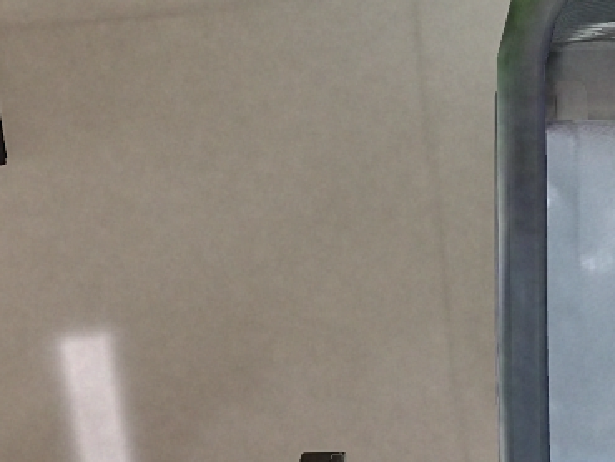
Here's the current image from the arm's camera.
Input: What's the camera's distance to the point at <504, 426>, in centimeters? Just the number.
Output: 24.2
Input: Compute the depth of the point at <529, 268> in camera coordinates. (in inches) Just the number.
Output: 9.3
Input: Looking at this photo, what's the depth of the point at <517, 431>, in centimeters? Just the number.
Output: 23.9
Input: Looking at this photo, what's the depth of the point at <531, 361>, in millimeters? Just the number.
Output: 240
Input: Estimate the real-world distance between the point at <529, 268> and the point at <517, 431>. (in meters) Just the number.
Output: 0.041
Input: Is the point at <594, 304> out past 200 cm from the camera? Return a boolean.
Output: false
